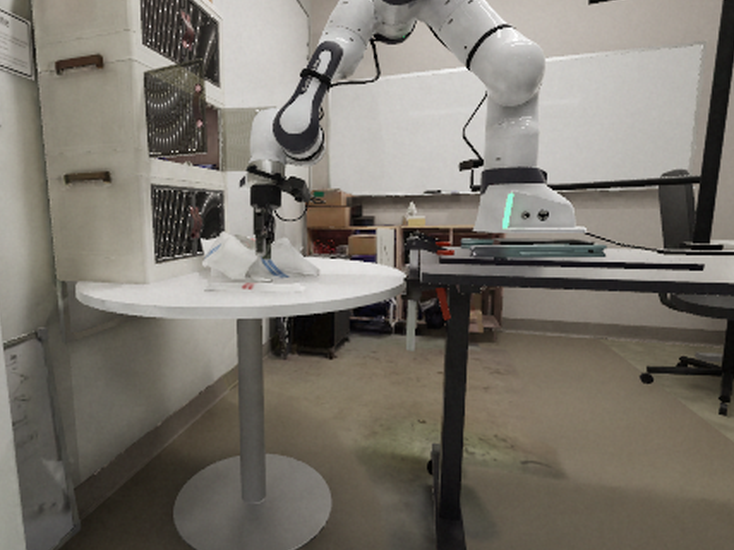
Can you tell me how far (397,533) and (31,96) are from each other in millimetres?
1549

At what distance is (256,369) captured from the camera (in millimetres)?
1220

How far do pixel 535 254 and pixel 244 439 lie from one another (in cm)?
95.3

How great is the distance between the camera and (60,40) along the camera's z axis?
0.91 meters

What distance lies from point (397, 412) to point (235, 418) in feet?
2.43

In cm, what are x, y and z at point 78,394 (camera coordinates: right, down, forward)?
(-85.8, 35.9, 112.3)

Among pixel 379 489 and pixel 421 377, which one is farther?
pixel 421 377

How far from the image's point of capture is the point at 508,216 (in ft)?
3.18

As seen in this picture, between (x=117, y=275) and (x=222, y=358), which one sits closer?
(x=117, y=275)

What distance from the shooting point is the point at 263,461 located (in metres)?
1.28

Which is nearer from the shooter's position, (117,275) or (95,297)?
(95,297)

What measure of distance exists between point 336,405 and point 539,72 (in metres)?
1.61

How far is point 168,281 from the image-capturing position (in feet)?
3.35

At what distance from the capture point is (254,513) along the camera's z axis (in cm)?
123.5

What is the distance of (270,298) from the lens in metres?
0.84

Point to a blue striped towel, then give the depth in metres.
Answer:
[288, 261], 1.099 metres

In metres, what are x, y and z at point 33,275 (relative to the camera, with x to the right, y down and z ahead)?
(-0.868, 0.001, 0.963)

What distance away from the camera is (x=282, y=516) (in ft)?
4.06
